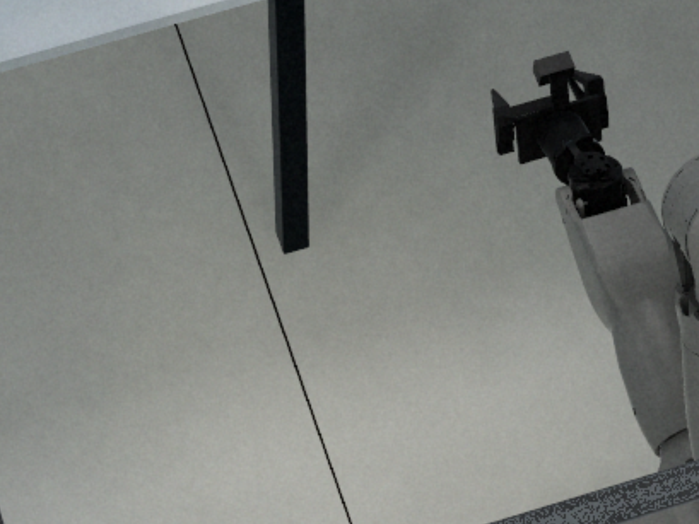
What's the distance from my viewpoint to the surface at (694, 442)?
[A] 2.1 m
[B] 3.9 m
B
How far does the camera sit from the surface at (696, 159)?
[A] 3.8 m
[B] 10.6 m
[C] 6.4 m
A
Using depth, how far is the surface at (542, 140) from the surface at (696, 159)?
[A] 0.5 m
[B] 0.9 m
A
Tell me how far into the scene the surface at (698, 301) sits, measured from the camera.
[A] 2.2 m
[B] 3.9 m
B
